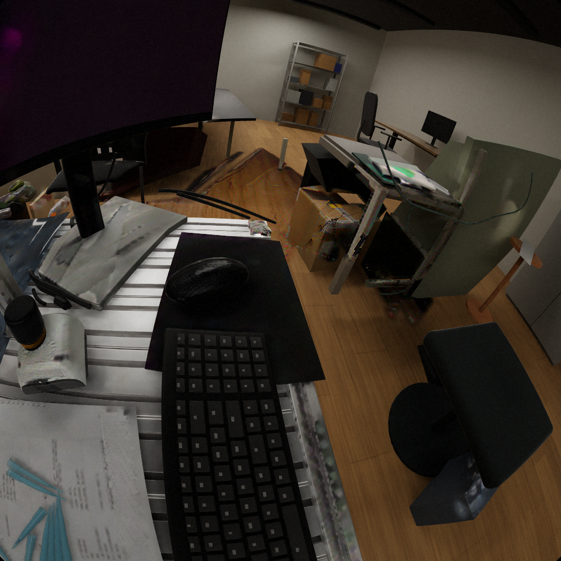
<question>Between the black keyboard at [251, 468] and the black computer mouse at [202, 286], what's closest to the camera?</question>
<answer>the black keyboard</answer>
<question>How far is the spot at pixel [120, 205] from me, looking through this camera?</question>
<answer>448 mm</answer>
<question>What's the distance to the spot at pixel [164, 259] from the camera position?</question>
<answer>385 mm</answer>
